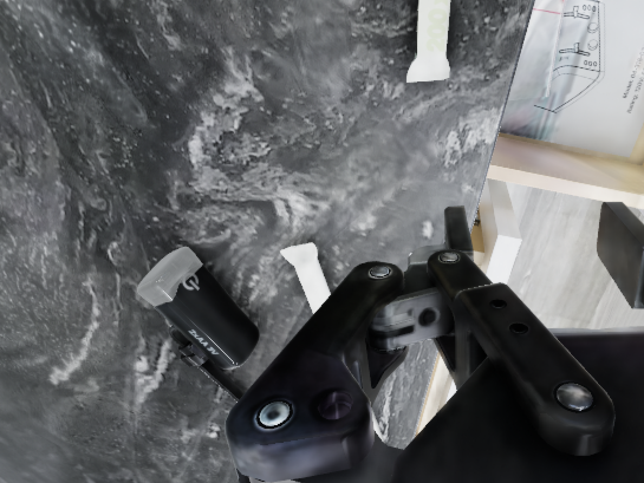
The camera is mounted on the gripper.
What's the camera depth reading for the spot at pixel x=320, y=431?
Seen from the camera, the spot at pixel x=320, y=431 lies at a depth of 8 centimetres.
Estimate depth: the long white wrapped straw at x=310, y=263.
Looking through the camera, the long white wrapped straw at x=310, y=263 is about 29 centimetres away.
Could you estimate how far the spot at pixel x=283, y=50 is from the camera?
In this image, the depth of the spot at pixel x=283, y=50 is roughly 24 centimetres.
Find the real distance, not the image one, between the spot at pixel x=56, y=173 and the long white wrapped straw at x=310, y=263.
Going straight from the spot at pixel x=56, y=173 to the long white wrapped straw at x=310, y=263 covers 16 centimetres.
Tell me which of the spot at pixel x=154, y=160 and the spot at pixel x=628, y=213 sits nearer to the lens.
In the depth comparison of the spot at pixel x=154, y=160 and the spot at pixel x=628, y=213, the closer one is the spot at pixel x=628, y=213.
